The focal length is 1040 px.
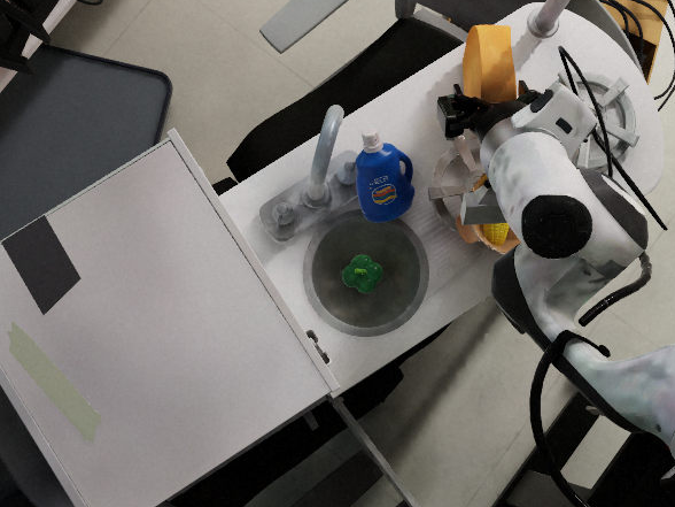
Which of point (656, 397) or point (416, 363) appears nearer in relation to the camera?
point (656, 397)

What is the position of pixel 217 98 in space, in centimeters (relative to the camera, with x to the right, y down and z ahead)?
(-26.2, -33.9, 227.2)

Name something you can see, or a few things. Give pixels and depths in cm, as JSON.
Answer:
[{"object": "play kitchen", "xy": [155, 259], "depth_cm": 95.7}, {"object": "tap spout", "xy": [332, 122], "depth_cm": 120.6}, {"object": "green pepper", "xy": [363, 270], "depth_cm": 133.0}, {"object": "blue detergent bottle", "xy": [385, 200], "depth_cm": 130.0}]

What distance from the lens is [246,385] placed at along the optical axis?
3.099 ft

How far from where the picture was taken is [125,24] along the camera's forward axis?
89.90 inches

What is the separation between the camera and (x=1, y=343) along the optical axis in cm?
94.0

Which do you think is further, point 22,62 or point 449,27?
point 449,27

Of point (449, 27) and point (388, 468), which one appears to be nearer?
point (388, 468)

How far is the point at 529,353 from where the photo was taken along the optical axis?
223.2 centimetres

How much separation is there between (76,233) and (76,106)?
122.4cm

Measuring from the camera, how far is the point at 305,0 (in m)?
1.625

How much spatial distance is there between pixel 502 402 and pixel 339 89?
80.1 centimetres

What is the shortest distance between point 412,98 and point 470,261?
0.755ft

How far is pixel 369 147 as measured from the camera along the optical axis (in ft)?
4.165

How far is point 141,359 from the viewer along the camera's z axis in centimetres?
94.4

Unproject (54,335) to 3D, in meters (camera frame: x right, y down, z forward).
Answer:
(-0.257, 0.074, 0.943)

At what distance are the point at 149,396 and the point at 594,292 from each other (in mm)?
486

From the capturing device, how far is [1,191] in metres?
2.080
